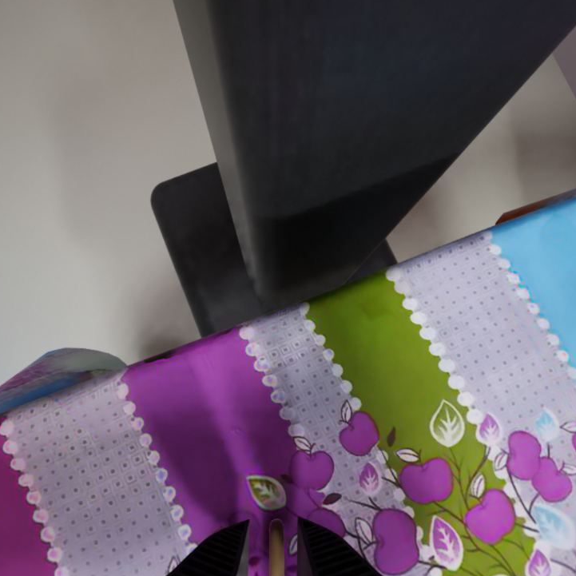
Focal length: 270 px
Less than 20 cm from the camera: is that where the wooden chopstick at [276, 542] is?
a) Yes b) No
a) Yes
